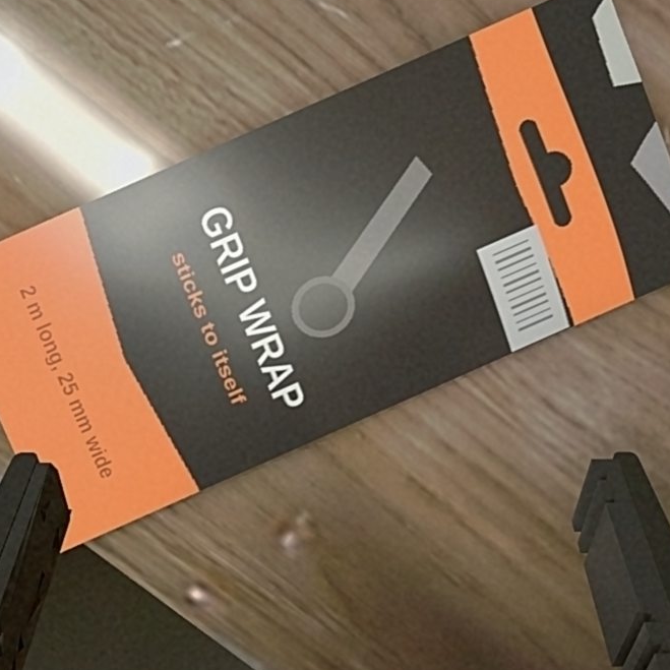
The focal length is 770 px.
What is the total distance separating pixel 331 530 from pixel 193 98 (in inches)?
5.31

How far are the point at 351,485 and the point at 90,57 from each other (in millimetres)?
147

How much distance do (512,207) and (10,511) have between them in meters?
0.155

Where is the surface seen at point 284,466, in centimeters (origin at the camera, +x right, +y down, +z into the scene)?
(-1.5, 3.9, 23.3)

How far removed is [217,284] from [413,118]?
74 mm

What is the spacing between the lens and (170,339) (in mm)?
224

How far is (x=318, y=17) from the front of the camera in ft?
0.712

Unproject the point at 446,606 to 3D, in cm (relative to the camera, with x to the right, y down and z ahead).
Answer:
(3.4, 8.2, 23.8)

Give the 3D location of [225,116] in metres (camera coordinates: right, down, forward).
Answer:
(-0.032, -0.064, 0.220)

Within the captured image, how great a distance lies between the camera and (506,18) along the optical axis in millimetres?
213

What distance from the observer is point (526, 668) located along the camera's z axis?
241 millimetres

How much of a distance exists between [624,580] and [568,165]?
13.9 cm

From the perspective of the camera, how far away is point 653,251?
0.719ft

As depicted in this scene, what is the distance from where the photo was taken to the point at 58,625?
115.7cm

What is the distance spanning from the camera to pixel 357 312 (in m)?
0.222

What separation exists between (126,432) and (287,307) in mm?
60

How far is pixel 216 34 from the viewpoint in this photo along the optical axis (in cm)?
21.8

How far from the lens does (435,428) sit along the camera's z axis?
23.2 centimetres
